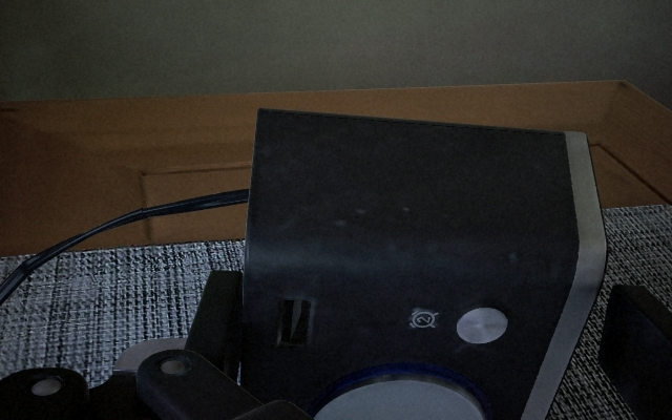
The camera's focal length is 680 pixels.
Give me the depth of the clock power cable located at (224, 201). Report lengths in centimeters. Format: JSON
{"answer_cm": 18.8}
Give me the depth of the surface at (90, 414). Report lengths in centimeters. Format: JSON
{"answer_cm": 10.6}
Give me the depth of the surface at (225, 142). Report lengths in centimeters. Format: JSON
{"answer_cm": 35.0}
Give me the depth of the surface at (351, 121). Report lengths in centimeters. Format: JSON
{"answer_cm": 16.3}
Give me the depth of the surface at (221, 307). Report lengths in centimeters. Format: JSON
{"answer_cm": 13.5}
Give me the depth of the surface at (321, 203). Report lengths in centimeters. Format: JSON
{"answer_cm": 13.2}
